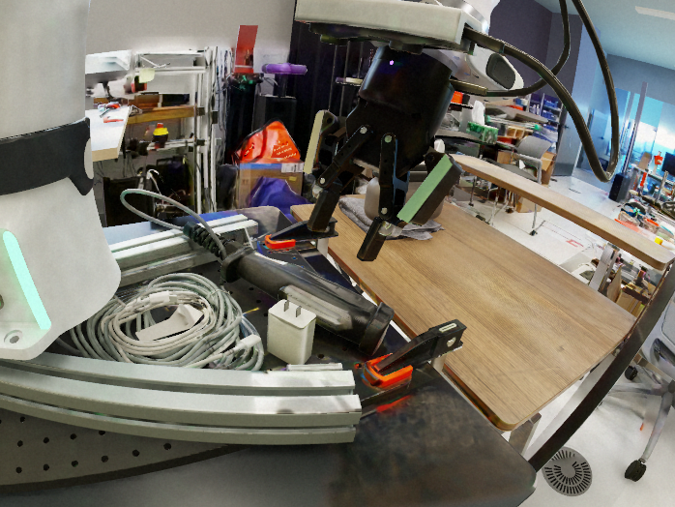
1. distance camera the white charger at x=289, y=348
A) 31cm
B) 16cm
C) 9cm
A)
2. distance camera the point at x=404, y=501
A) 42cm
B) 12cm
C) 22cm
C)
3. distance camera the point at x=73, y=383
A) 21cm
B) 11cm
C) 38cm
A)
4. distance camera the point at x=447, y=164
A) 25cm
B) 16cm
A)
